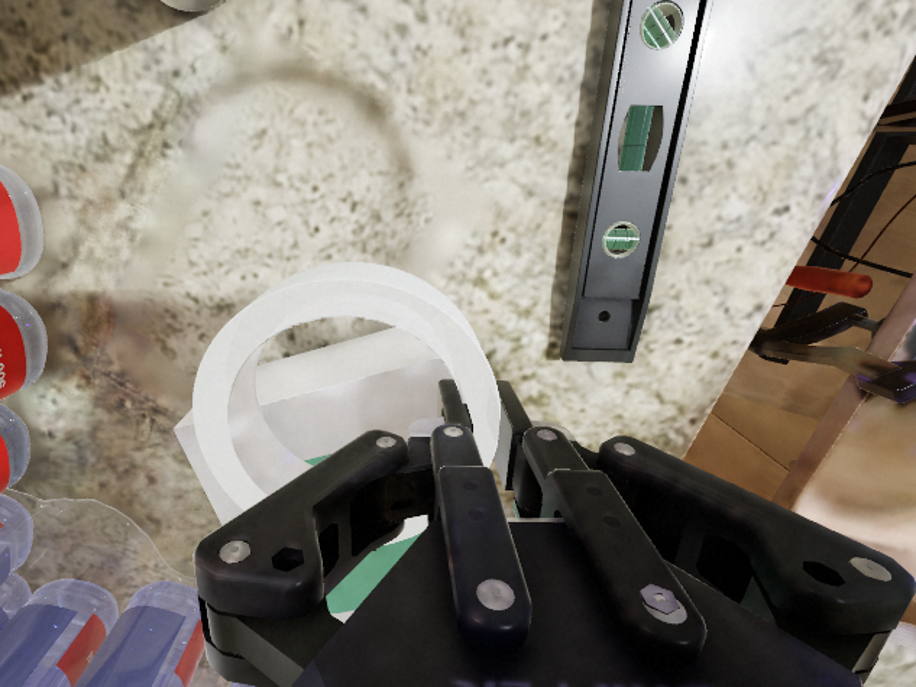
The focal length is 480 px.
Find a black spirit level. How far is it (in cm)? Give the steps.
Position in the image: (650, 77)
Opposite edges: (597, 86), (691, 102)
Apparent span = √((691 − 597)² + (102 − 86)²) = 95 px
True span ≈ 4.2 cm
Depth = focal length × true span ÷ apparent span = 480 × 4.2 ÷ 95 = 21.2 cm
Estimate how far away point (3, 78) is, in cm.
23.7
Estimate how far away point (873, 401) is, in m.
0.33
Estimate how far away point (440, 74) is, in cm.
23.2
